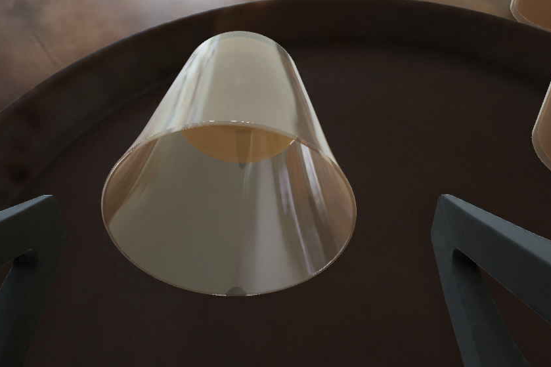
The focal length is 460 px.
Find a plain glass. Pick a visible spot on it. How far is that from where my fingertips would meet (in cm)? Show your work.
Where the fingertips would meet: at (248, 214), depth: about 12.3 cm
Plain glass: at (242, 146), depth: about 20.2 cm
Ahead = object depth - fingertip depth = 20.2 - 12.3 = 7.9 cm
Right of the fingertips: about -0.7 cm
Down from the fingertips: about -2.0 cm
Distance = sqrt(ahead^2 + right^2 + down^2) = sqrt(7.9^2 + (-0.7)^2 + (-2.0)^2) = 8.2 cm
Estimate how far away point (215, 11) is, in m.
0.25
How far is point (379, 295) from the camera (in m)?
0.17
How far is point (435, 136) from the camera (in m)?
0.22
